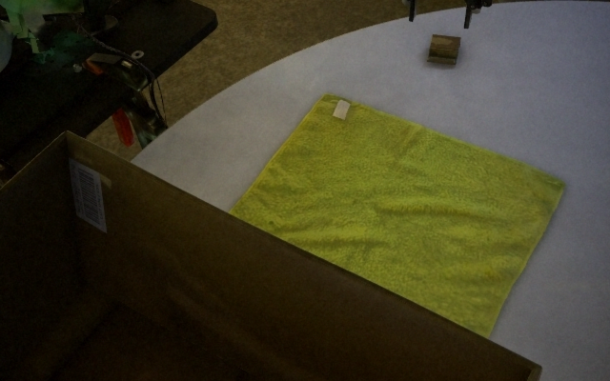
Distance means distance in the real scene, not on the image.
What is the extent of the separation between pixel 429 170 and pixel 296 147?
0.183m

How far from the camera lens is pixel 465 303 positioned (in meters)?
0.741

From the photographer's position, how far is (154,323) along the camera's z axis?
76.2 centimetres

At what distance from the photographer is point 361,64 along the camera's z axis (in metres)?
1.012

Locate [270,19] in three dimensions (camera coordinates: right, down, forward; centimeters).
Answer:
(-12.0, -58.8, 227.1)

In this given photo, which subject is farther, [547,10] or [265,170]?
[547,10]

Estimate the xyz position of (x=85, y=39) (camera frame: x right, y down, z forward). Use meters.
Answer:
(-0.342, -0.235, 1.029)

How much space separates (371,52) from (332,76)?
0.078 metres

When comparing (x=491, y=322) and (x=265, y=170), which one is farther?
(x=265, y=170)

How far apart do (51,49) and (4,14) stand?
18.0cm

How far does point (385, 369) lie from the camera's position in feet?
1.680

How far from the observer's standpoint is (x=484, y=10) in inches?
41.70

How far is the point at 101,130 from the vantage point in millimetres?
2024

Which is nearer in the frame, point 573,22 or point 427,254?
point 427,254

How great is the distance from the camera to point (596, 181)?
0.828 metres

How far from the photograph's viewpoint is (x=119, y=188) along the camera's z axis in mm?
598

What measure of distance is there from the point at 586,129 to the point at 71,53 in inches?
29.75
